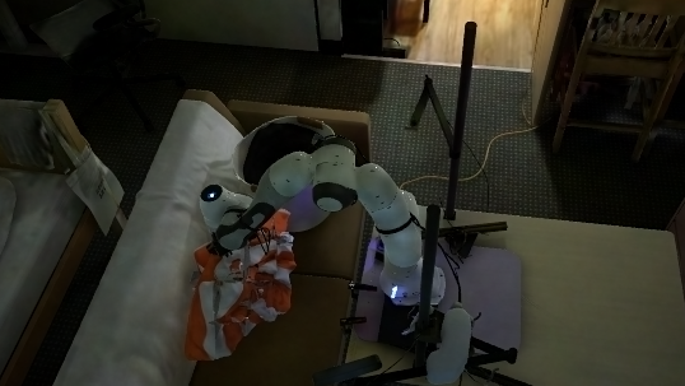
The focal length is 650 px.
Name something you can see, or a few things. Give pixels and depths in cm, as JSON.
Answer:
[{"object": "bar chair", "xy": [595, 42], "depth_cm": 300.4}, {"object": "white basket", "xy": [320, 129], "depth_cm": 272.0}, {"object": "office chair", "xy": [71, 33], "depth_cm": 352.9}]

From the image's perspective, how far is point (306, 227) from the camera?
2.74 meters

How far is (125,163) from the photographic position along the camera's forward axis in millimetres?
3654

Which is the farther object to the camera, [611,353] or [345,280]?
[345,280]

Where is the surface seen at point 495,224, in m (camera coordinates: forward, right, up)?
(2.389, 0.561, -0.116)

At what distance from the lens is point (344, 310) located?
259.4cm

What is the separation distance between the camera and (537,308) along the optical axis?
7.289 feet

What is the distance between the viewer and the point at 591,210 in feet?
10.90

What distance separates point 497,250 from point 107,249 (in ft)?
6.53

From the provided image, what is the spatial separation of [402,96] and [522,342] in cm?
203.7

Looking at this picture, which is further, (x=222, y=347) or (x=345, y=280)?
(x=345, y=280)

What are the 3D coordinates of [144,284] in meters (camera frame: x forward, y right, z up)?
(2.257, -0.679, -0.315)

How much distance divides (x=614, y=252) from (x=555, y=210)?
3.310ft

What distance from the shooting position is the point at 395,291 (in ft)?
7.11

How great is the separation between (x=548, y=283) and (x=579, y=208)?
3.907 feet

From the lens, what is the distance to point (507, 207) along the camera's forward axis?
335.9 centimetres

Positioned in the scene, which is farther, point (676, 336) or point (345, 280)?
point (345, 280)

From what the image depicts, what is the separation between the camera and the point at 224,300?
2.23 metres
